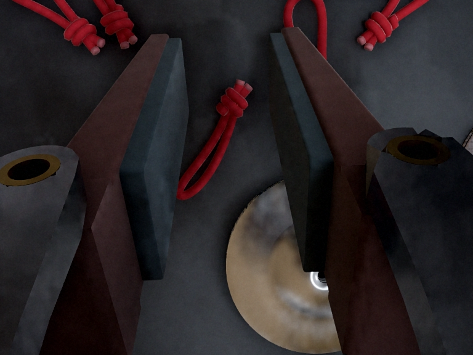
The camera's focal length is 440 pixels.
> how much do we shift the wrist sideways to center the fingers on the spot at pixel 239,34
0.4 centimetres right.
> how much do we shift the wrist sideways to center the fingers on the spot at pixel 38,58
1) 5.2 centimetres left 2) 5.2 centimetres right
1)
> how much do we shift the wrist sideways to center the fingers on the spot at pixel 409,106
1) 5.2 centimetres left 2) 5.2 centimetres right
2)
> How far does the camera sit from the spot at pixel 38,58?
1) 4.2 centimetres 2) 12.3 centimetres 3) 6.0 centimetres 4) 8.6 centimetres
2)
